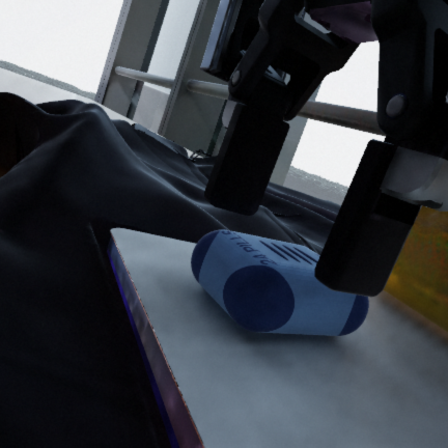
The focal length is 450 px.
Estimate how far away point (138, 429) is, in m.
0.09
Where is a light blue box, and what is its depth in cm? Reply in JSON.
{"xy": [241, 275], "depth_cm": 12.3}
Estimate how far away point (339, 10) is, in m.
0.13
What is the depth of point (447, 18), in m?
0.10
